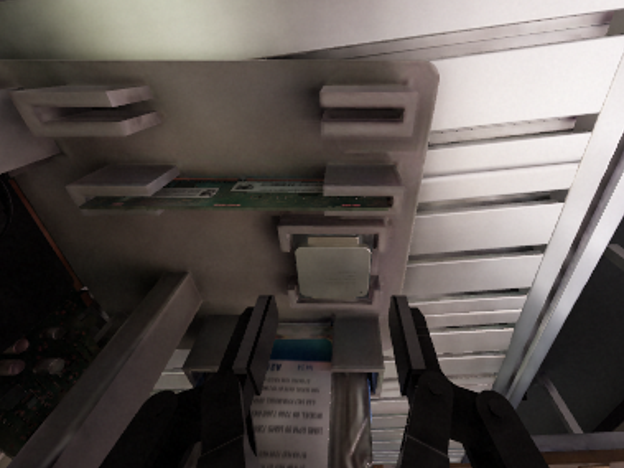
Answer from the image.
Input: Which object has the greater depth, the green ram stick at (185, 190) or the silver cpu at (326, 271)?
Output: The silver cpu
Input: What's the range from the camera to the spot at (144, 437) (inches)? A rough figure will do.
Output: Around 4 in
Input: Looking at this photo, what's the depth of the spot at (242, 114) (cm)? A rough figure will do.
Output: Around 12 cm
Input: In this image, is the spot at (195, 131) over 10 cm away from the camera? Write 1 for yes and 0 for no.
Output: 1
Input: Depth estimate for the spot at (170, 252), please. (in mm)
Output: Around 178 mm
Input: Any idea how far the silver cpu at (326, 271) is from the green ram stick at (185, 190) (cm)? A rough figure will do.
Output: Around 8 cm
